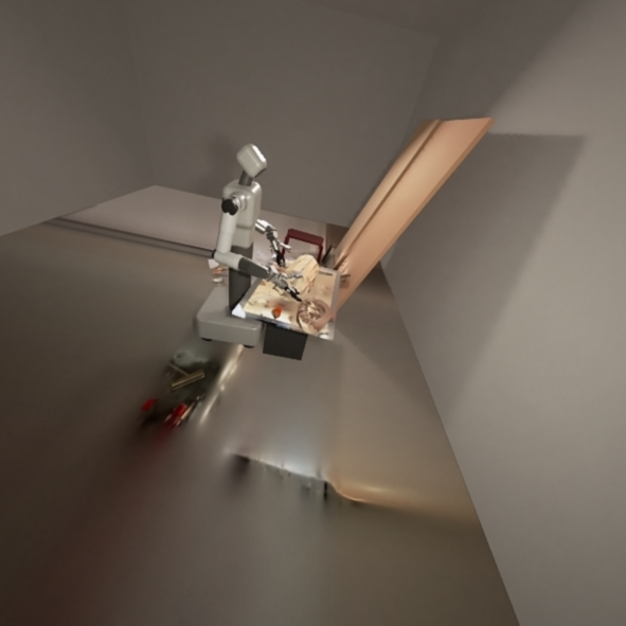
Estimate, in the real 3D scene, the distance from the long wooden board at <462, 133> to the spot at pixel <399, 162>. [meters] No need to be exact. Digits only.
0.9
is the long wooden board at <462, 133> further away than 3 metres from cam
No.
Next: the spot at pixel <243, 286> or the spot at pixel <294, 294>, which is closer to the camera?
spot at pixel <294, 294>
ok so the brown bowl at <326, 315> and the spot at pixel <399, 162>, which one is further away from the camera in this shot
spot at pixel <399, 162>
